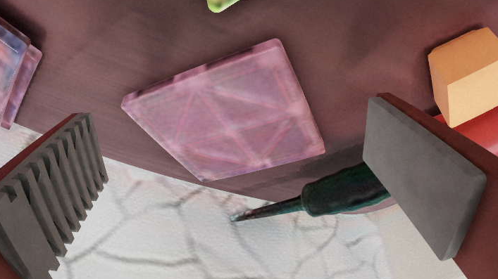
Q1. How far is the pink square tile at 249,88 in front of your fingers, counting only the direction they point?
A1. about 4.6 centimeters

Q2. How far is the small orange cube in front of your fingers, counting only the direction they point?
A2. about 2.1 centimeters

Q3. How far is point 112,139 in front of your fingers, counting only the direction they point?
A3. about 7.5 centimeters

Q4. does the tool need to go right to center on the small orange cube
A4. yes

Q5. do i go right to grab point 112,139?
A5. no

Q6. Please tell me if, in the camera image, the end effector must shift up or down to be aimed at point 112,139.
A6. down

